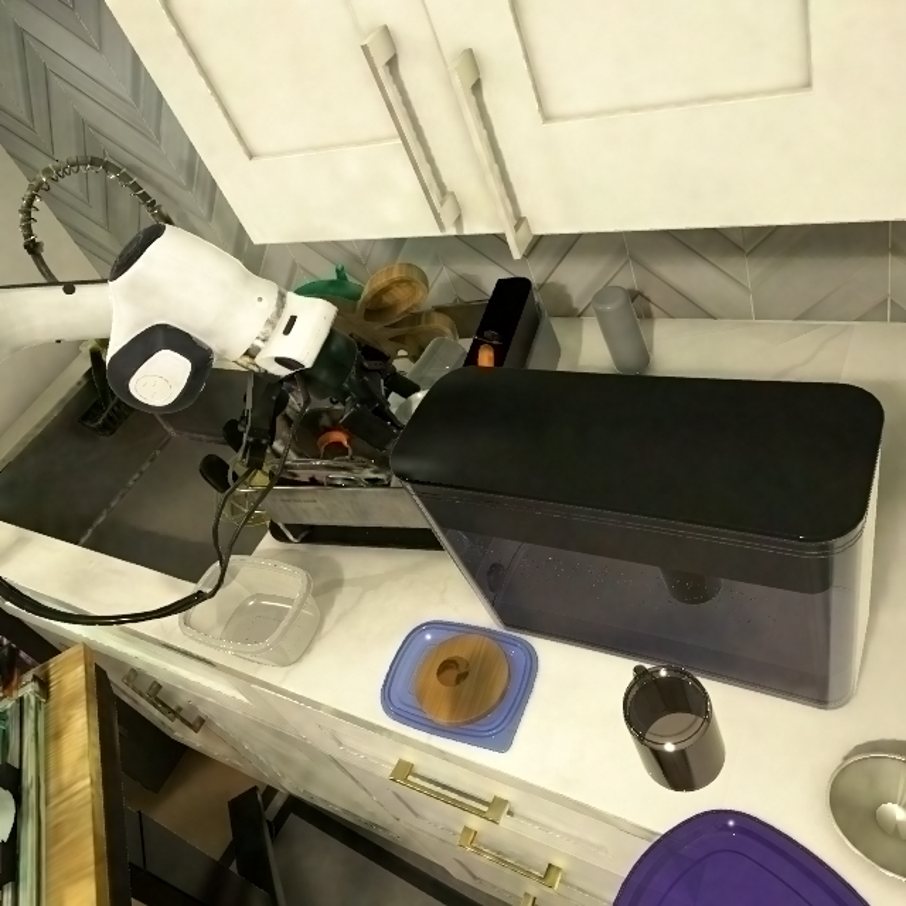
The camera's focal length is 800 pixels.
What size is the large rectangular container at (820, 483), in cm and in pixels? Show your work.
True size ≈ 36.3 cm
Edges: (420, 402), (874, 470)
Apparent size = √((874 - 420)² + (470 - 402)²) = 459 px
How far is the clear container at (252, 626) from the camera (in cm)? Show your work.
True size ≈ 11.8 cm
Edges: (236, 656), (269, 559)
Apparent size = √((269 - 236)² + (656 - 559)²) = 102 px
Depth = focal length × true size / apparent size = 800 × 11.8 / 102 = 92.5 cm
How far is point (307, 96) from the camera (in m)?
0.64
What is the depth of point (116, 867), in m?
1.09
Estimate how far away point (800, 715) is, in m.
0.67
